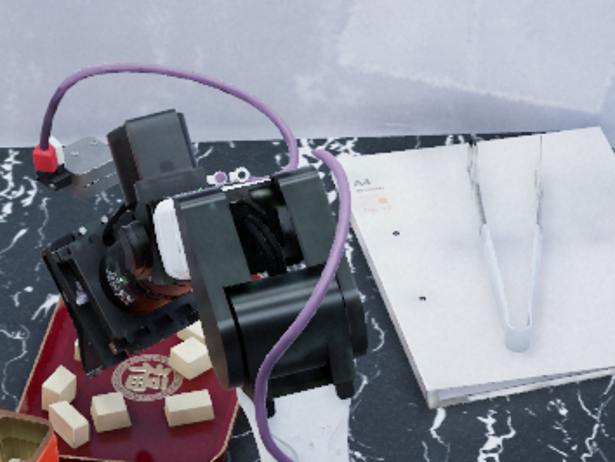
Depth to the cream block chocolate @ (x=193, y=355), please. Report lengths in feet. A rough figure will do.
I'd estimate 8 ft.
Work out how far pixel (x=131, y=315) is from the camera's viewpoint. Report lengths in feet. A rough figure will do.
Around 8 ft.
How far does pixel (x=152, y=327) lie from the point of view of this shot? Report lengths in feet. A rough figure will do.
Close to 8 ft.
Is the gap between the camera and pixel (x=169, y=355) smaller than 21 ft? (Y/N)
Y
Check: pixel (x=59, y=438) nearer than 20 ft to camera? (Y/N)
Y
